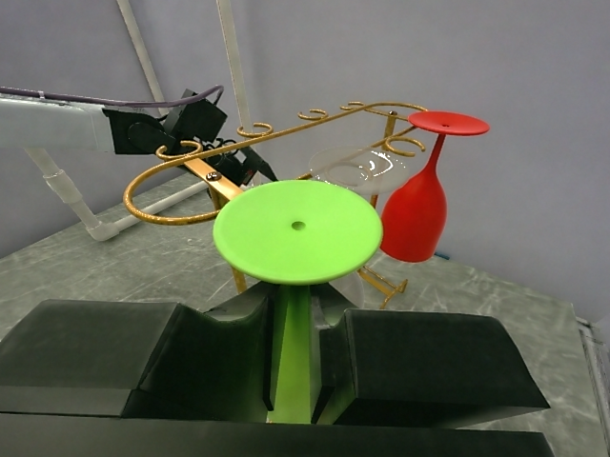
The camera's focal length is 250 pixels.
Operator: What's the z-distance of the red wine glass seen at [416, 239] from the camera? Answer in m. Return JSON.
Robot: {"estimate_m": 0.301}
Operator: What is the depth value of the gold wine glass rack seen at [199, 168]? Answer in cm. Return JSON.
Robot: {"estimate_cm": 17.9}
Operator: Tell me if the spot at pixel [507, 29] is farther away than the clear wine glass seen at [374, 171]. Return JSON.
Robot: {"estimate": true}
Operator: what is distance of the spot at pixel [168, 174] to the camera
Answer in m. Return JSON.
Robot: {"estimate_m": 0.901}
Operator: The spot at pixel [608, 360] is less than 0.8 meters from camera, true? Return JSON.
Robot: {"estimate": true}
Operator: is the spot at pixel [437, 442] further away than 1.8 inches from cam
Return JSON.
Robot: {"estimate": false}
